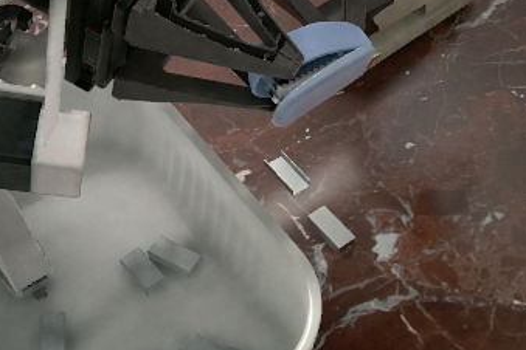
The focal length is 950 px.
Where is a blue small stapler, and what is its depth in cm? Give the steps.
Location: (335, 48)
Endpoints: (262, 97), (360, 29)
Span in the image = √((360 − 262)² + (97 − 29)²) = 119 px
Real span ≈ 5.8 cm
Depth = focal length × real span / span in the image = 950 × 5.8 / 119 = 46.3 cm
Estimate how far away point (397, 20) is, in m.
0.664
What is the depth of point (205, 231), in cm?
54.3
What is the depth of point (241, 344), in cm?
49.8
